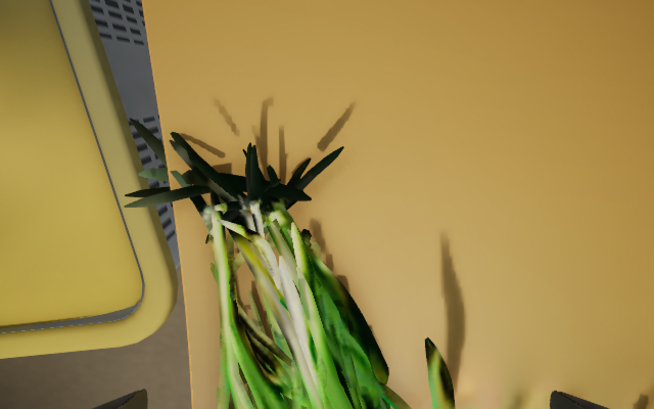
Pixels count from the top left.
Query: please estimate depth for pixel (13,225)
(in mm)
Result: 610 mm.
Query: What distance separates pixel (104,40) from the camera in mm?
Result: 650 mm.
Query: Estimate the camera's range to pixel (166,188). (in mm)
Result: 354 mm.
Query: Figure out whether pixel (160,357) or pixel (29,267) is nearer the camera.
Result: Pixel (29,267).
